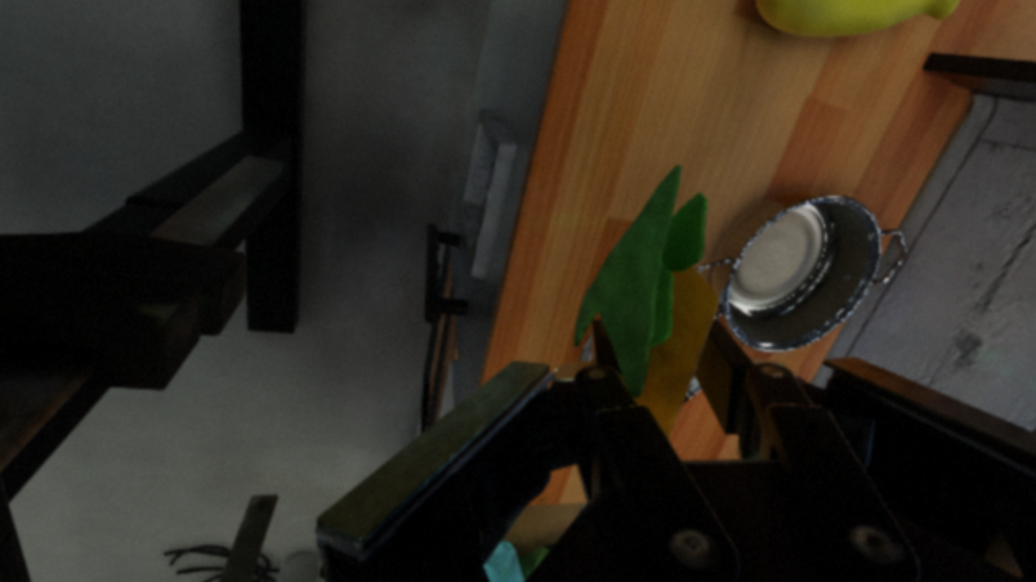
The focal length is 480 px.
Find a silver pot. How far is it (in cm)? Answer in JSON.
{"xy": [830, 257], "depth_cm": 30.5}
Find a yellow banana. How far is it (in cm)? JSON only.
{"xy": [868, 7], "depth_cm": 21.1}
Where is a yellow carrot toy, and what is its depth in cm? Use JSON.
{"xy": [654, 357], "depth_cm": 13.9}
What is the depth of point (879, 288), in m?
0.32
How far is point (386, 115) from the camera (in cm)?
72.6
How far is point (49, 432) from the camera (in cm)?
26.2
